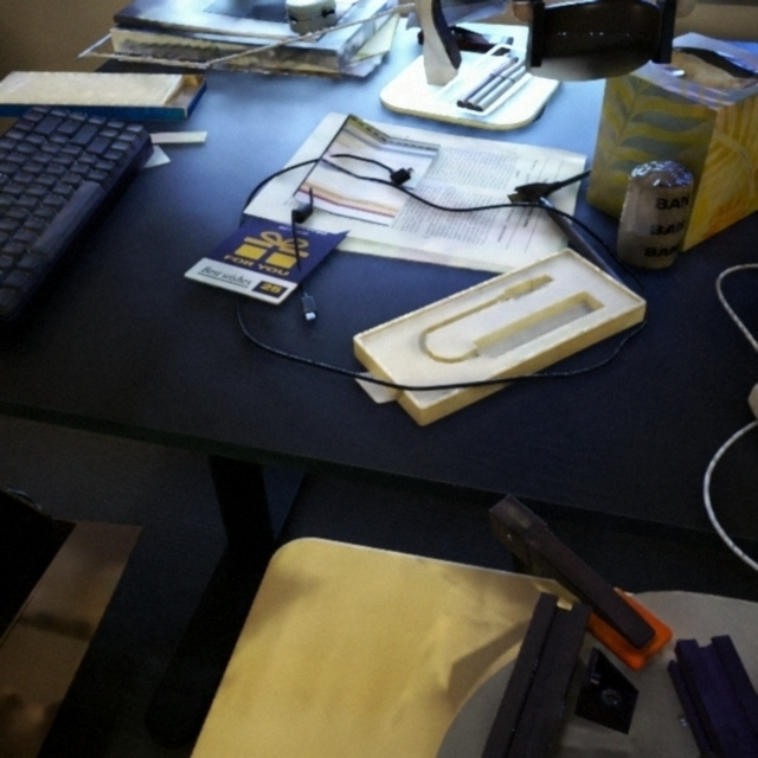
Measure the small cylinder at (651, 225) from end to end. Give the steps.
Physical size ~ 8.6 cm
Edge pixels: (642, 267), (666, 161)
Size in the image = sqrt((666 - 642)**2 + (267 - 161)**2) = 109 px
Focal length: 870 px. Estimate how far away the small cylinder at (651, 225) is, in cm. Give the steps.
Depth = focal length * physical size / size in the image = 870 * 8.6 / 109 = 68.6 cm
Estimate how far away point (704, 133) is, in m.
0.67
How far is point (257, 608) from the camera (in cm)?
46.0
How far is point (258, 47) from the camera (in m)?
1.01
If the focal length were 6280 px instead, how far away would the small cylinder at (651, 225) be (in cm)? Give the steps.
Depth = focal length * physical size / size in the image = 6280 * 8.6 / 109 = 495.5 cm
